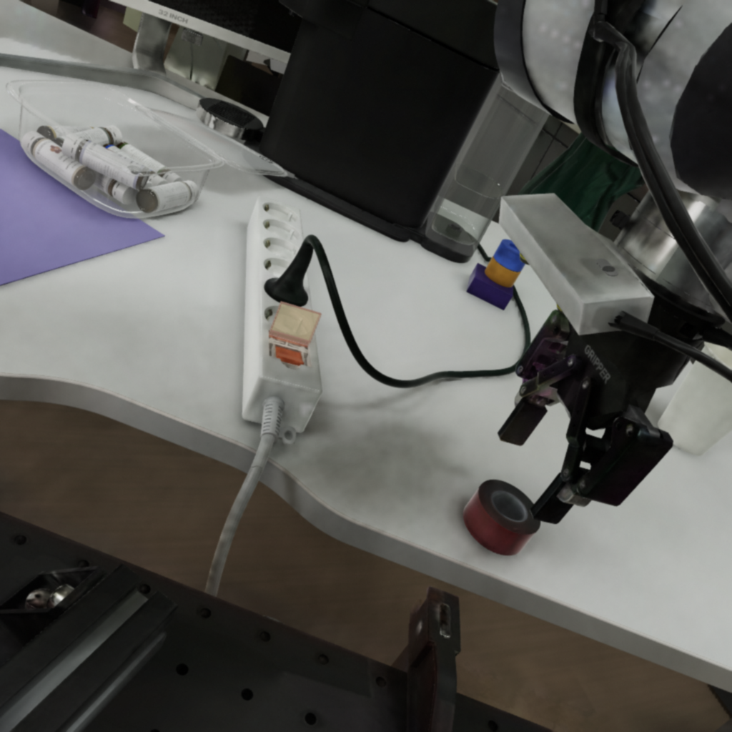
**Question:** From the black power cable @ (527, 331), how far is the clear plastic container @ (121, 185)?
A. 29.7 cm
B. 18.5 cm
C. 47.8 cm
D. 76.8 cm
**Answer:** C

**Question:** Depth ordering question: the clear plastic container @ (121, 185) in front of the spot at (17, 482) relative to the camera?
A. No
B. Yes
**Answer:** B

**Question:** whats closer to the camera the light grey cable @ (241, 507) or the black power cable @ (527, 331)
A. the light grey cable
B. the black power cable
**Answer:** A

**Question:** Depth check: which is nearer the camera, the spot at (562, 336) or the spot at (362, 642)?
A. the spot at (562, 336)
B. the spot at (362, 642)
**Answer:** A

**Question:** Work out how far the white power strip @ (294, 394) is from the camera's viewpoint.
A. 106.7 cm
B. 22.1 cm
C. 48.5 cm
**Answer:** C

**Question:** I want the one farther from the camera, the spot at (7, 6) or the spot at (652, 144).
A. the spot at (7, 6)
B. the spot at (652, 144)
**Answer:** A

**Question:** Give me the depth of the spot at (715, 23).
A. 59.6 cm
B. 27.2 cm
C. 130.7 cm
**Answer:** B

